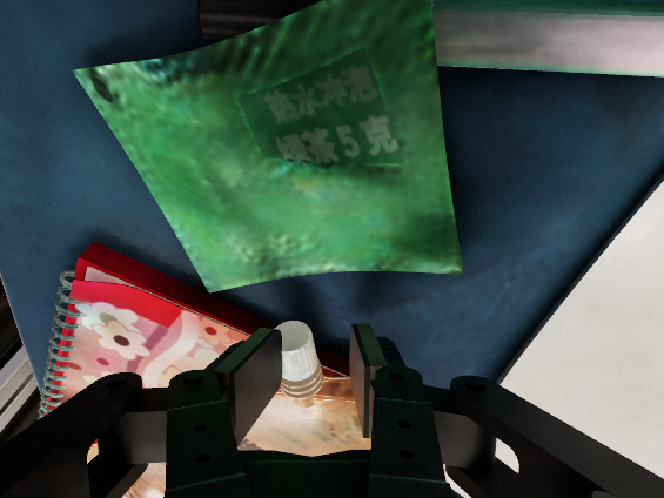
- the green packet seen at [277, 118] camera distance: 0.114 meters
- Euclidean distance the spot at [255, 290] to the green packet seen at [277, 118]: 0.079 meters
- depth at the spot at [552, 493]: 0.086 meters
